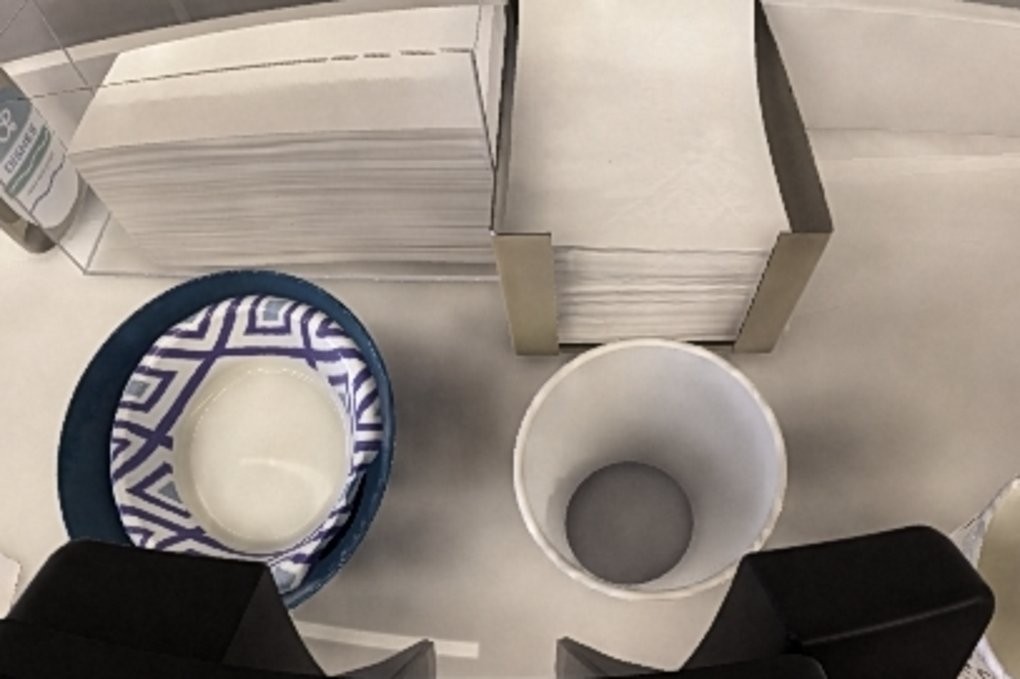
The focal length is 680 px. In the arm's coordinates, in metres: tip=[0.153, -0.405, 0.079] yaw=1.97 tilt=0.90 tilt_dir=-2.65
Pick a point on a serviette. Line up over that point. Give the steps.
Serviette: at (595, 164)
Going straight down, the gripper lands at: (534, 654)
Offset right in the image ≈ 0.041 m
Offset up in the image ≈ 0.208 m
Image right, in the arm's axes = (cos(yaw), sin(yaw)) = (cos(1.97), sin(1.97)) = (-0.389, 0.921)
Image up, in the arm's axes = (-sin(yaw), cos(yaw)) = (-0.921, -0.389)
Move = offset right × image right + offset up × image up = 0.041 × (-0.389, 0.921) + 0.208 × (-0.921, -0.389) = (-0.208, -0.043) m
Goal = tip + move = (0.153, -0.405) + (-0.208, -0.043) = (-0.055, -0.448) m
Distance to move = √((-0.208)² + (-0.043)²) = 0.212 m
Lined up before moving (within 0.02 m)? 0.212 ≥ 0.02, so no
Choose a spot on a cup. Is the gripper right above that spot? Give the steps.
Cup: at (667, 472)
Going straight down, the gripper lands at: (534, 654)
Offset right in the image ≈ 0.066 m
Offset up in the image ≈ 0.082 m
Image right, in the arm's axes = (cos(yaw), sin(yaw)) = (cos(1.97), sin(1.97)) = (-0.389, 0.921)
Image up, in the arm's axes = (-sin(yaw), cos(yaw)) = (-0.921, -0.389)
Move = offset right × image right + offset up × image up = 0.066 × (-0.389, 0.921) + 0.082 × (-0.921, -0.389) = (-0.101, 0.029) m
Goal = tip + move = (0.153, -0.405) + (-0.101, 0.029) = (0.052, -0.376) m
Distance to move = √((-0.101)² + 0.029²) = 0.105 m
Lined up (within 0.02 m)? 0.105 ≥ 0.02, so no
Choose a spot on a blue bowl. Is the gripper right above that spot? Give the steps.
Blue bowl: at (98, 409)
Going straight down, the gripper lands at: (534, 654)
Offset right in the image ≈ -0.216 m
Offset up in the image ≈ 0.104 m
Image right, in the arm's axes = (cos(yaw), sin(yaw)) = (cos(1.97), sin(1.97)) = (-0.389, 0.921)
Image up, in the arm's axes = (-sin(yaw), cos(yaw)) = (-0.921, -0.389)
Move = offset right × image right + offset up × image up = -0.216 × (-0.389, 0.921) + 0.104 × (-0.921, -0.389) = (-0.012, -0.239) m
Goal = tip + move = (0.153, -0.405) + (-0.012, -0.239) = (0.141, -0.644) m
Distance to move = √((-0.012)² + (-0.239)²) = 0.239 m
Lined up (within 0.02 m)? 0.239 ≥ 0.02, so no
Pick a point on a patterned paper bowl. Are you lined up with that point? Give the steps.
Patterned paper bowl: at (246, 437)
Going straight down, the gripper lands at: (534, 654)
Offset right in the image ≈ -0.143 m
Offset up in the image ≈ 0.105 m
Image right, in the arm's axes = (cos(yaw), sin(yaw)) = (cos(1.97), sin(1.97)) = (-0.389, 0.921)
Image up, in the arm's axes = (-sin(yaw), cos(yaw)) = (-0.921, -0.389)
Move = offset right × image right + offset up × image up = -0.143 × (-0.389, 0.921) + 0.105 × (-0.921, -0.389) = (-0.041, -0.173) m
Goal = tip + move = (0.153, -0.405) + (-0.041, -0.173) = (0.112, -0.578) m
Distance to move = √((-0.041)² + (-0.173)²) = 0.178 m
Lined up (within 0.02 m)? 0.178 ≥ 0.02, so no
